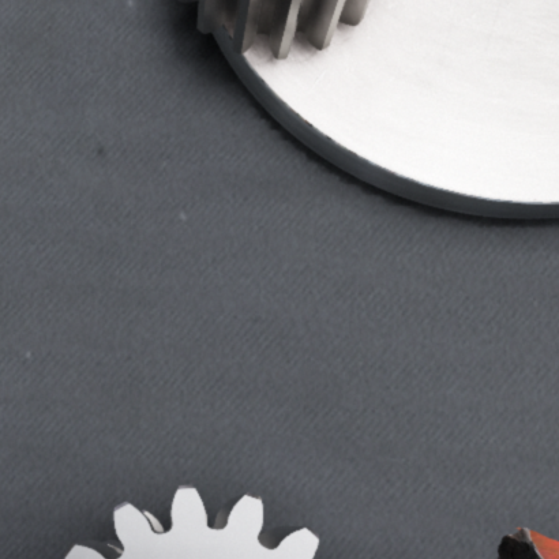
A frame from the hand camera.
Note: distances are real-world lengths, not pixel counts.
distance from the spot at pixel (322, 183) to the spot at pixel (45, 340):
64 millimetres
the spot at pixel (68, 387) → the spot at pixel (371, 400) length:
59 millimetres
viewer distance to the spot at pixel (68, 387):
148 millimetres
